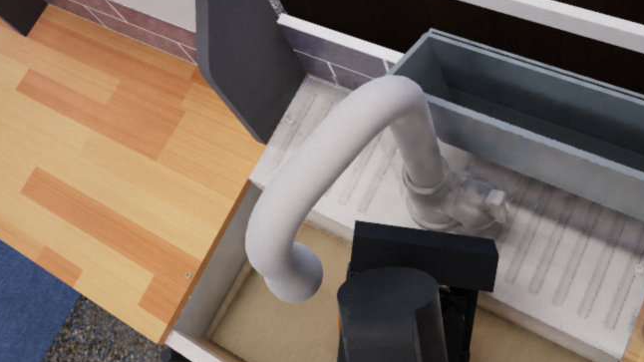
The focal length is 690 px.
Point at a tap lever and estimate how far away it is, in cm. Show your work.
Pixel: (480, 214)
Opposite edges: (456, 197), (507, 214)
Apparent size = √((507 − 456)² + (214 − 197)²) = 54 px
Real size ≈ 3.8 cm
Distance from the camera = focal length × real size ÷ apparent size = 690 × 3.8 ÷ 54 = 48.6 cm
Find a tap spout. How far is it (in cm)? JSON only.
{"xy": [326, 142], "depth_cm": 34.8}
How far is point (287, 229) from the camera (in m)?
0.350
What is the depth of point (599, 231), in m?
0.519
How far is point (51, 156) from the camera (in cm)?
71.1
